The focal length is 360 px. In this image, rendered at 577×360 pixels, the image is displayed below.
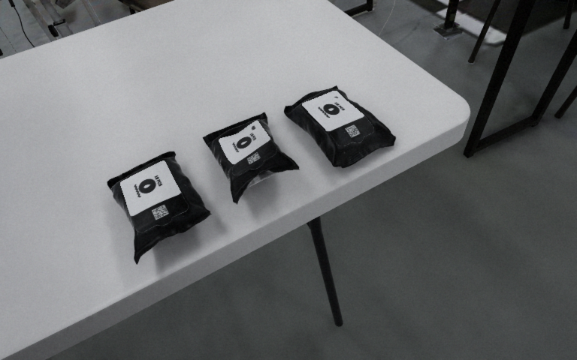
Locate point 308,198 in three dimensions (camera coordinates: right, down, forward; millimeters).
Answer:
(22, 21, 401)

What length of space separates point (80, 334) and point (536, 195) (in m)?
1.360

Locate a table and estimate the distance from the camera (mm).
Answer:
(62, 25), 1266 mm

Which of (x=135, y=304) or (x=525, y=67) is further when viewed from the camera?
(x=525, y=67)

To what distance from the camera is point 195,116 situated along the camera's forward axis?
516mm

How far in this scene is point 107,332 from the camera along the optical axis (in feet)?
3.651

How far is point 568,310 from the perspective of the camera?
0.987 meters

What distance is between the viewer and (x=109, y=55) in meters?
0.655

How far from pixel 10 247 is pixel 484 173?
4.466ft

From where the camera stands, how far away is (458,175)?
1.311 m

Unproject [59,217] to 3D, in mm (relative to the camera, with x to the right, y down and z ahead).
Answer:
(-273, 45, 429)

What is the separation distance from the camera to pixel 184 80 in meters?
0.576

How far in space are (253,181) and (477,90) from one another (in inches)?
60.05

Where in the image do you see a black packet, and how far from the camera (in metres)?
(321,117), 0.440 metres

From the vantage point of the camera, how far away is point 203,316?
110.5cm

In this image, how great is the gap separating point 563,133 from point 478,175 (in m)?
0.398

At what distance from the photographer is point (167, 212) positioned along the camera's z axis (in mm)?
364

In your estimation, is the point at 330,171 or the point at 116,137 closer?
the point at 330,171

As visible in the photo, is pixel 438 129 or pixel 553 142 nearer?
pixel 438 129
